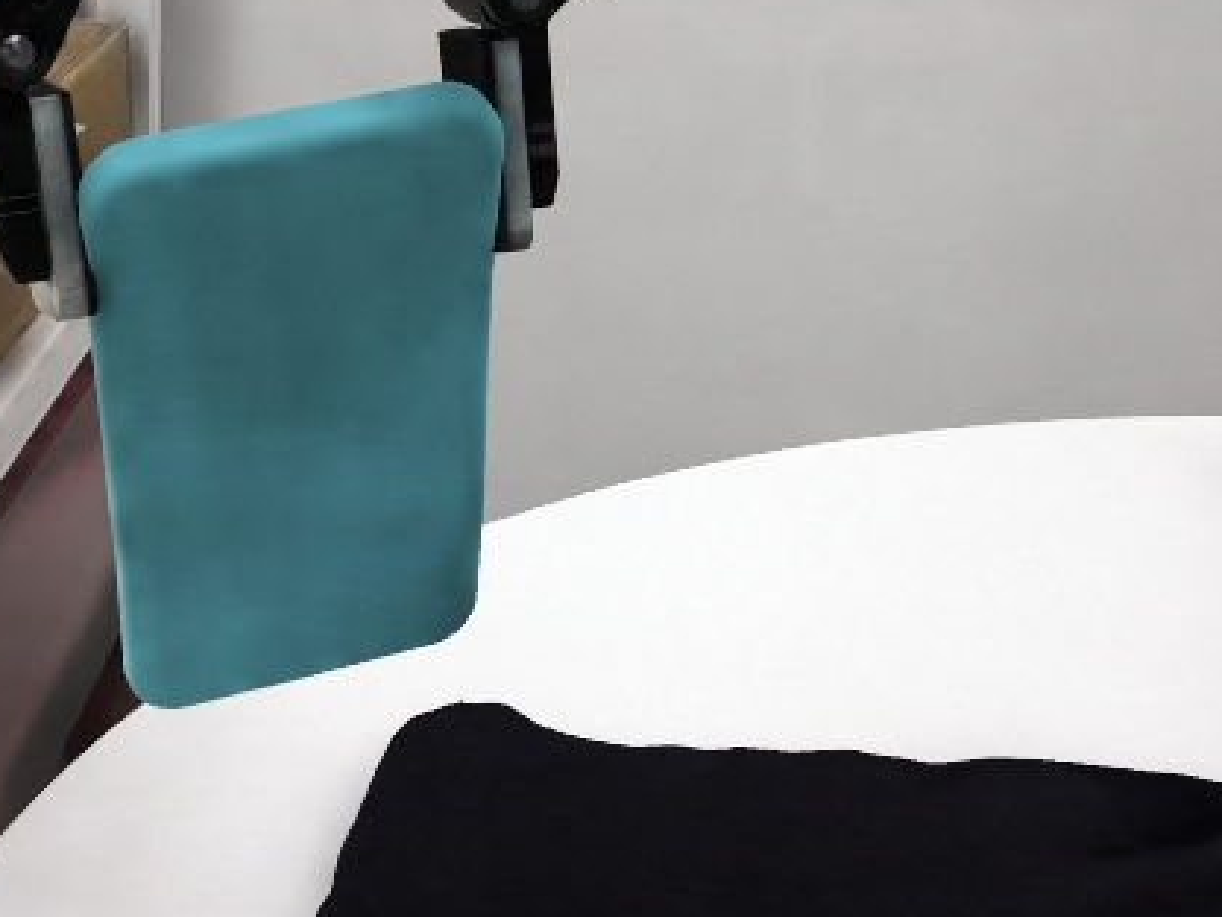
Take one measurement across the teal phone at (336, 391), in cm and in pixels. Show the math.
True size ≈ 7.1 cm
Edges: (100, 416), (489, 376)
Apparent size = √((489 - 100)² + (416 - 376)²) = 391 px
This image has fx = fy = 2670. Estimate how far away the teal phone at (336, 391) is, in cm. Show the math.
Depth = focal length · true size / apparent size = 2670 · 7.1 / 391 = 48.5 cm
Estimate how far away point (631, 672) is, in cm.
74.1
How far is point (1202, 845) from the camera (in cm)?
64.3
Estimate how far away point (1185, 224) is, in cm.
121.7
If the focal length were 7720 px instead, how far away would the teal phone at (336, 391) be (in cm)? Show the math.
Depth = focal length · true size / apparent size = 7720 · 7.1 / 391 = 140.2 cm
